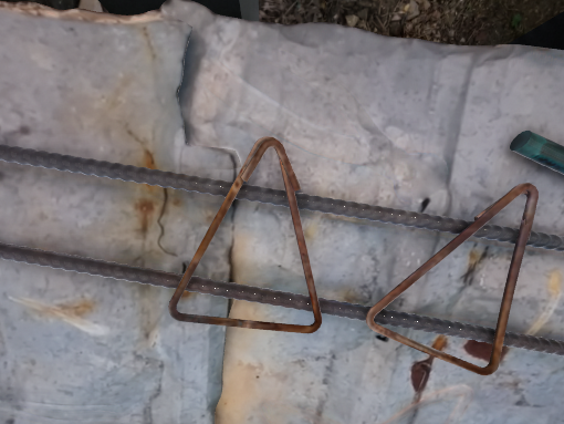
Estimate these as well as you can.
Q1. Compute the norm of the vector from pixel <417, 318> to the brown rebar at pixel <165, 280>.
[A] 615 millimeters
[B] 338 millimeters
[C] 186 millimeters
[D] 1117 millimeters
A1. [C] 186 millimeters

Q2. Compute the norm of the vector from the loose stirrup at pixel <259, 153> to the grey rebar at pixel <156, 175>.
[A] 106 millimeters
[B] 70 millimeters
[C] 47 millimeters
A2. [B] 70 millimeters

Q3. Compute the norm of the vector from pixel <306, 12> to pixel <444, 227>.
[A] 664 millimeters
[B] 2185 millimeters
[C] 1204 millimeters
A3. [C] 1204 millimeters

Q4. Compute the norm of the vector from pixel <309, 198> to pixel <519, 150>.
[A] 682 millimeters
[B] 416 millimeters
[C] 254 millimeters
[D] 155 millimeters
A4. [D] 155 millimeters

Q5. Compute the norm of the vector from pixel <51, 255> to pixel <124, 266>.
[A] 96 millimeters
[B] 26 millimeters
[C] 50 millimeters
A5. [C] 50 millimeters

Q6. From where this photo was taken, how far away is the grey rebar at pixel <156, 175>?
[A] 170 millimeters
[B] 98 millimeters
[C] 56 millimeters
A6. [A] 170 millimeters

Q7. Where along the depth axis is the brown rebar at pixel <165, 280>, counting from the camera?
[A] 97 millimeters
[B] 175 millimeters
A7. [B] 175 millimeters

